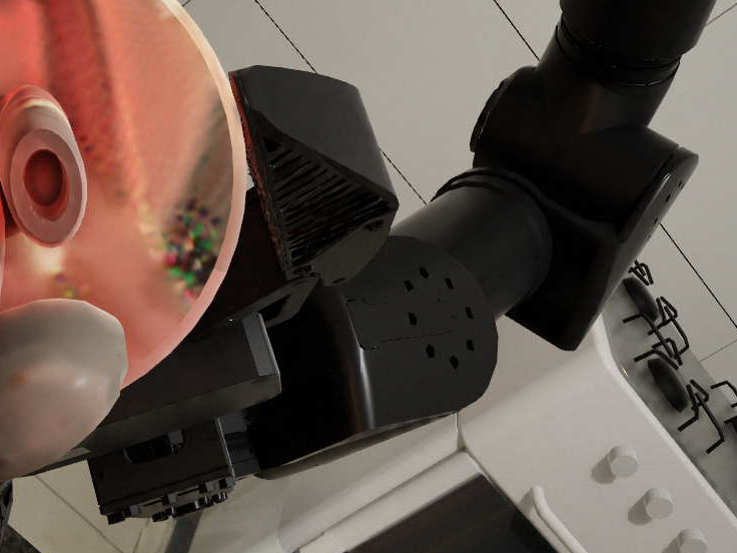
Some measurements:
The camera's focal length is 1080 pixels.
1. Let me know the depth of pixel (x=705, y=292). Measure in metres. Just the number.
2.037
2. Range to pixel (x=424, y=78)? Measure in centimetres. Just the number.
187.8
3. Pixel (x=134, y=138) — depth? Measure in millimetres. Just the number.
167
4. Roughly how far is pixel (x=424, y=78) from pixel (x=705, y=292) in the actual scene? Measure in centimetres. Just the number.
68.0
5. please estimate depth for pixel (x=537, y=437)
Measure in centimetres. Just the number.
142.6
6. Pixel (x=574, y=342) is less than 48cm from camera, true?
No
